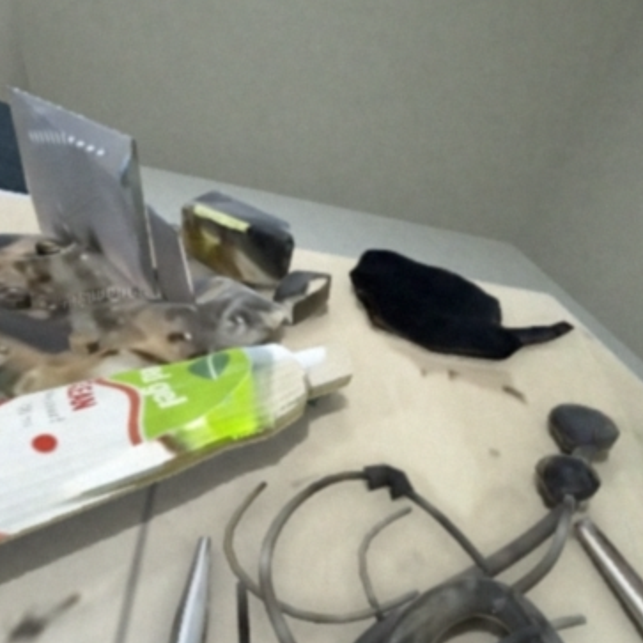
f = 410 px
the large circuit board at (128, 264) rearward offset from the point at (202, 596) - 13.8 cm.
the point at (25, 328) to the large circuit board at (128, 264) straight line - 6.9 cm.
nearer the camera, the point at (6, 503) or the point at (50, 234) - The point at (6, 503).
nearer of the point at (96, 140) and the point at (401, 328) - The point at (96, 140).
